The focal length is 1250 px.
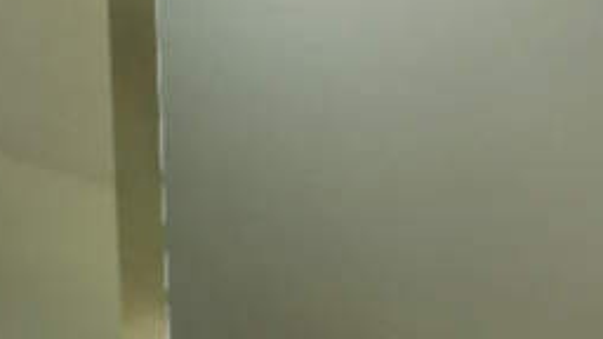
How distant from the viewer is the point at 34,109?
41.0 cm

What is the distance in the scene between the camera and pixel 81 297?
30.7 centimetres

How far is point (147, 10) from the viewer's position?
0.387 ft

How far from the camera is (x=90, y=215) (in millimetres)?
377

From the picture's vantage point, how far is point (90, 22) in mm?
406

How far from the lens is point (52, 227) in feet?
1.163

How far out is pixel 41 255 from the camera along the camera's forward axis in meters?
0.328

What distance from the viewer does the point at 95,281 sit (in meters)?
0.322
